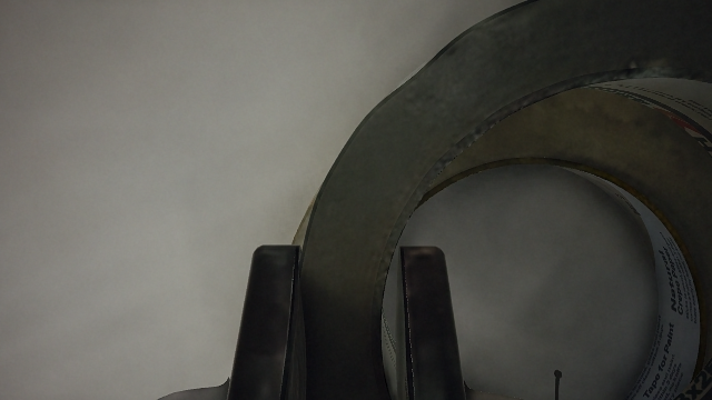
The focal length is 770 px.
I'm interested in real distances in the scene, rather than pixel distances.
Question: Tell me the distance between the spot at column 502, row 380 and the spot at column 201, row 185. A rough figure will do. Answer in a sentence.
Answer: The Euclidean distance from the spot at column 502, row 380 to the spot at column 201, row 185 measures 9 cm.

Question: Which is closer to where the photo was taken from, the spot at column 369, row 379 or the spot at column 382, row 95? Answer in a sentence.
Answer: Out of the spot at column 369, row 379 and the spot at column 382, row 95, closest to the camera is the spot at column 369, row 379.

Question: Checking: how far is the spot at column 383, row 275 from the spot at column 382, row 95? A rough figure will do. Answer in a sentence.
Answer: From the spot at column 383, row 275 to the spot at column 382, row 95 it is 9 cm.

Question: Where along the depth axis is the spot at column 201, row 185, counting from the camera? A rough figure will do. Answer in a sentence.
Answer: The camera sees the spot at column 201, row 185 at a depth of 19 cm.

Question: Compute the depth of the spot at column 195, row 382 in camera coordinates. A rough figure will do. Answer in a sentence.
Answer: The estimated depth of the spot at column 195, row 382 from the camera is 20 cm.

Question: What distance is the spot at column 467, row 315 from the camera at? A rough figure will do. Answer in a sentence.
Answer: In this image, the depth of the spot at column 467, row 315 is roughly 20 cm.

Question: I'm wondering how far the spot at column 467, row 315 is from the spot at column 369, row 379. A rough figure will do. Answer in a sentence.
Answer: Measured point to point, the spot at column 369, row 379 and the spot at column 467, row 315 are 9 cm apart.

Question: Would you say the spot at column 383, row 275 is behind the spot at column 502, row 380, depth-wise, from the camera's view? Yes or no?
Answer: no

